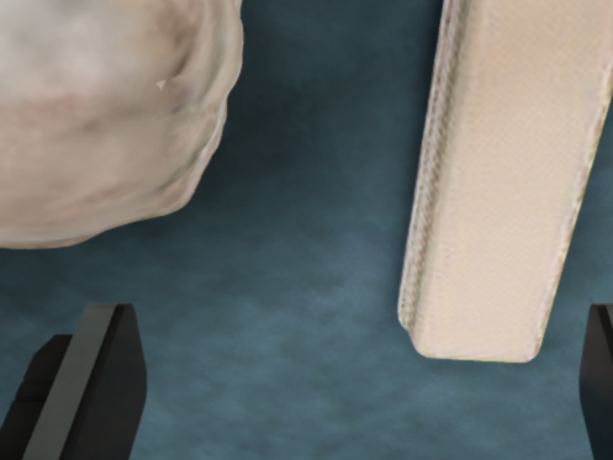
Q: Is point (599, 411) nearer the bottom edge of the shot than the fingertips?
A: yes
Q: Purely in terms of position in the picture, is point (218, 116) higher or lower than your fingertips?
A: higher
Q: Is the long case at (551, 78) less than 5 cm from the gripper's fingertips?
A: no
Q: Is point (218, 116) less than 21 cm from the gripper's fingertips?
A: yes
